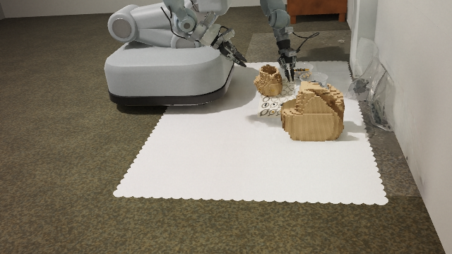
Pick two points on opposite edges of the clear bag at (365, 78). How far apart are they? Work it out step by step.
Physical span ≈ 23.0 cm
Opposite edges: (353, 100), (377, 58)
Apparent span = √((377 − 353)² + (100 − 58)²) = 48 px
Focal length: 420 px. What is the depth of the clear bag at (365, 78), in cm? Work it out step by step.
Distance from the camera = focal length × physical span / apparent span = 420 × 23.0 / 48 = 201.2 cm
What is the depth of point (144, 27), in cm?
203.8
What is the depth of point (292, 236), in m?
1.217
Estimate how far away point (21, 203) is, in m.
1.466
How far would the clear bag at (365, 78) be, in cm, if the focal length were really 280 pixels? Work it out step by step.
Distance from the camera = focal length × physical span / apparent span = 280 × 23.0 / 48 = 134.2 cm
